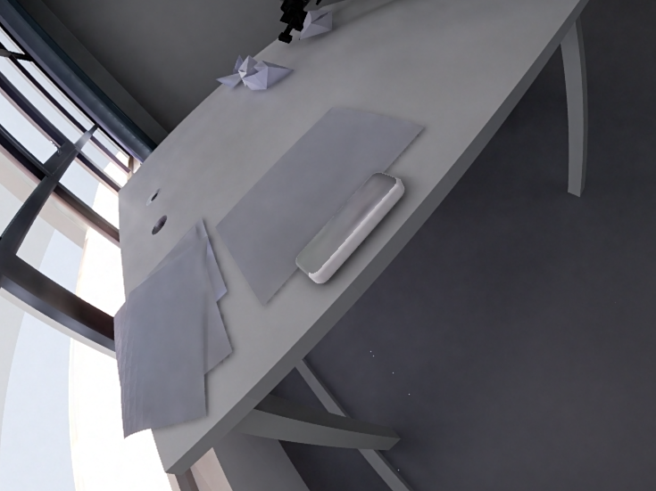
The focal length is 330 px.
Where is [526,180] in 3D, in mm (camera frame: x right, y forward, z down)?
(744, 1065, -243)

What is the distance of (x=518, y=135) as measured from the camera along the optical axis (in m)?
1.20

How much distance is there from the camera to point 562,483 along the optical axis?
0.52 m

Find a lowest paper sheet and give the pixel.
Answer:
[219,281]

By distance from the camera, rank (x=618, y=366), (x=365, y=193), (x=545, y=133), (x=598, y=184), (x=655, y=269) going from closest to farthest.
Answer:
(x=365, y=193)
(x=618, y=366)
(x=655, y=269)
(x=598, y=184)
(x=545, y=133)

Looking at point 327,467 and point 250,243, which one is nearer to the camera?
point 250,243

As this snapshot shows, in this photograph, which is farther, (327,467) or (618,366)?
(327,467)

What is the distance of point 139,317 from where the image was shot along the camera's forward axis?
475mm

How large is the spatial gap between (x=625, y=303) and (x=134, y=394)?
1161 mm

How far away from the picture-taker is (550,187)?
0.99 metres

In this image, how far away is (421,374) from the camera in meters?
0.90

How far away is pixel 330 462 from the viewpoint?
2.849 ft

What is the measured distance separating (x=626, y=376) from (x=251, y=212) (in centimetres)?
98.7

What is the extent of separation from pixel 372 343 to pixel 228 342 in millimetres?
782

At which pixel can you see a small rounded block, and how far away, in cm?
(314, 263), 31.8 cm

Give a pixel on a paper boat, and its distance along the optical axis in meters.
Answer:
(269, 77), 0.772 meters

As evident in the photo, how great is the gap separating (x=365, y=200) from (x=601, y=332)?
2.772ft

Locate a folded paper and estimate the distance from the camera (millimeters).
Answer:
(313, 22), 838 millimeters

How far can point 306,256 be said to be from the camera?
12.95 inches

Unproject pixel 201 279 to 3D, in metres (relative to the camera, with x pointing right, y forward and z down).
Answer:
(-0.177, 0.434, 0.047)

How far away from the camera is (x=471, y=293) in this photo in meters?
0.96
